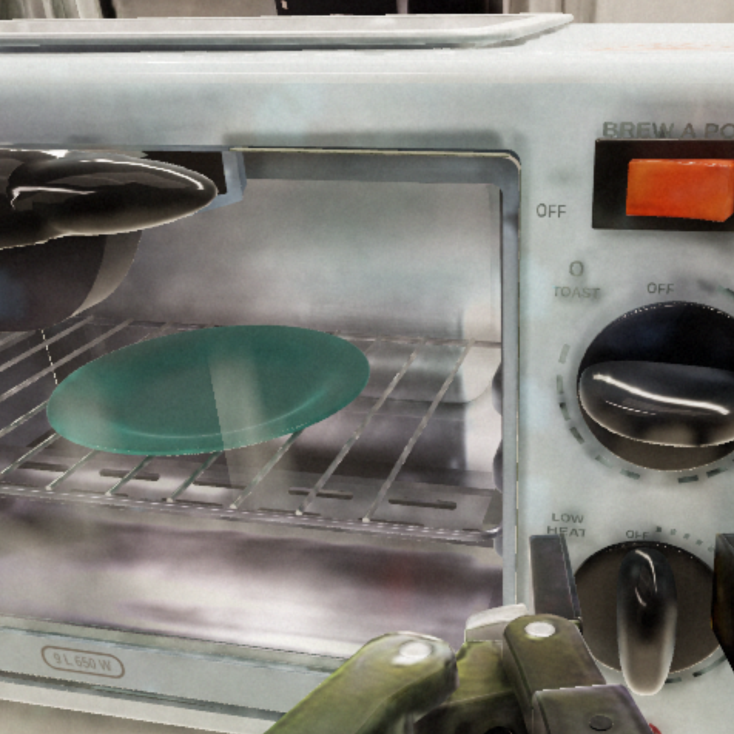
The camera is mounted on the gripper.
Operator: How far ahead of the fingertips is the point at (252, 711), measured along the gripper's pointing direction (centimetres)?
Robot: 5
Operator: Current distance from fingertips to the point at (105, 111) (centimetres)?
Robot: 14
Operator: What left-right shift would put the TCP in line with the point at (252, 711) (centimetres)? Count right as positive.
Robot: -10
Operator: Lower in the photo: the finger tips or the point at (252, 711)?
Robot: the point at (252, 711)
